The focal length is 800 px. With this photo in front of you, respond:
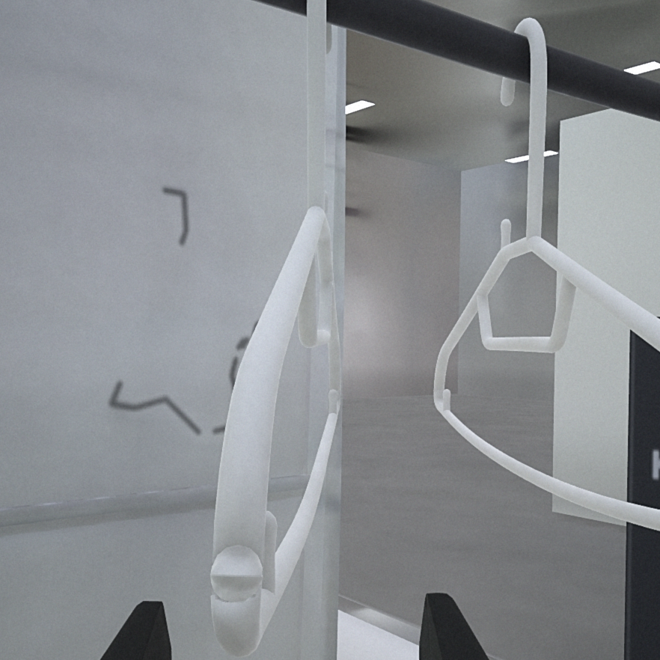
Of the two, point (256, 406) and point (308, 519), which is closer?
point (256, 406)

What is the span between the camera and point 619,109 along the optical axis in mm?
417

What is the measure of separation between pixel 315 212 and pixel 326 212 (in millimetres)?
60

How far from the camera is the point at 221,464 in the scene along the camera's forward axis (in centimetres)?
11.7

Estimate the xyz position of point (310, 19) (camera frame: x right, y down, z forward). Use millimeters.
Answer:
(-7, -105, 273)

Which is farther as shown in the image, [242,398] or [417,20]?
[417,20]

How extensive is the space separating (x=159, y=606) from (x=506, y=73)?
1.031 feet

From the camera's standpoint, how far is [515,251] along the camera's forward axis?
367 mm

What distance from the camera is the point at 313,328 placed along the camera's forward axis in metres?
0.24

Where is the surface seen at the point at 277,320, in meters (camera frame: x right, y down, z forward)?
(-0.010, -0.002, 0.149)

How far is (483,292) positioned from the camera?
43.2 cm

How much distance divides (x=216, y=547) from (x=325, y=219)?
7.43 inches

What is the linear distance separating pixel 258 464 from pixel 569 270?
20.9 centimetres

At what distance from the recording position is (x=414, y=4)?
0.32 m

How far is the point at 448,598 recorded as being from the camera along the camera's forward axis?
10.4cm

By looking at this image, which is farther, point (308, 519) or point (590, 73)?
point (590, 73)

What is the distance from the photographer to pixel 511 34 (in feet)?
1.16
